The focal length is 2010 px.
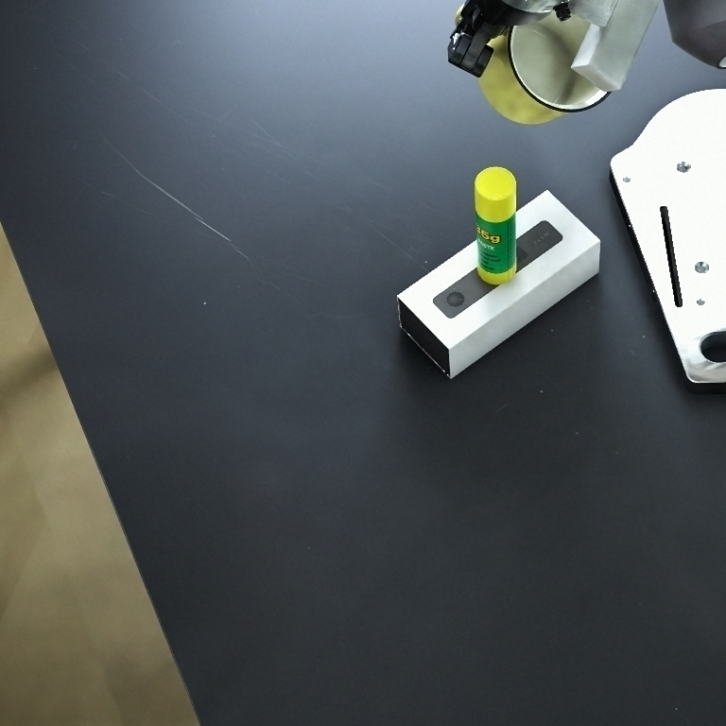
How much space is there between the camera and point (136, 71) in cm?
175.3

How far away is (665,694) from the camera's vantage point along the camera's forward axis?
1.429 metres

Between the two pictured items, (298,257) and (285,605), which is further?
(298,257)

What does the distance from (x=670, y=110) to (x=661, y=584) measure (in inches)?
16.58

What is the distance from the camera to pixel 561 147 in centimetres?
168.0

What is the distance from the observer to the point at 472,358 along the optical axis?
1.572 meters

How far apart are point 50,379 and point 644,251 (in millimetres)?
1059

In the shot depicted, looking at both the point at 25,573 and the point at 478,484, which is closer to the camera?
the point at 478,484

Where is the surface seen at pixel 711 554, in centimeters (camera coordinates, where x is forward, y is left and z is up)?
(148.2, -25.6, -14.1)

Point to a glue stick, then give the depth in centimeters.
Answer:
(493,252), 152.3 centimeters

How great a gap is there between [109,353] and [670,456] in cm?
45.0

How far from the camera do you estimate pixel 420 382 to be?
1574 mm

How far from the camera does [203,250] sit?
65.02 inches

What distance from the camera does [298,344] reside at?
159.9 centimetres

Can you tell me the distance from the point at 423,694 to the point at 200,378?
1.045 feet

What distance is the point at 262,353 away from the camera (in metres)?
1.597

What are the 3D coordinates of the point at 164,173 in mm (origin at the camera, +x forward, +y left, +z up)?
(1695, 167, 159)

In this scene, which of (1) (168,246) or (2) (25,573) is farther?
(2) (25,573)
